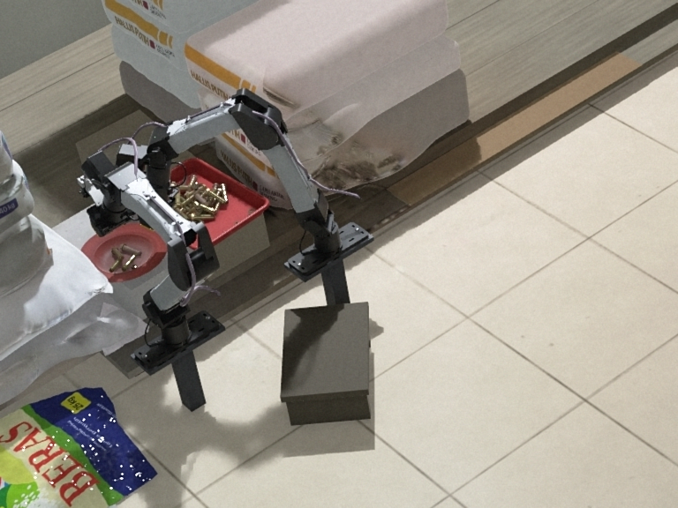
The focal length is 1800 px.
What's the camera depth reading for the surface at (66, 481) (metres)? Round it.
Approx. 4.1 metres.
What's the camera depth reading for the surface at (299, 40) (metres)? Round it.
Approx. 4.5 metres.
What's the camera depth reading for the dark grey-brown box at pixel (309, 386) (metres)? Round it.
Approx. 4.1 metres.
What's the camera depth reading for the surface at (111, 254) (metres)? Round it.
Approx. 4.4 metres.
What's the camera depth reading for the surface at (100, 422) (metres)? Round it.
Approx. 4.2 metres.
What's the camera depth reading for the surface at (348, 325) (metres)? Round it.
Approx. 4.2 metres.
If I'm looking through this camera, how far away is the surface at (376, 3) (metres)? Round it.
Approx. 4.6 metres.
9 metres — is the surface at (19, 257) closer than that to the camera? Reply YES or NO.
YES.
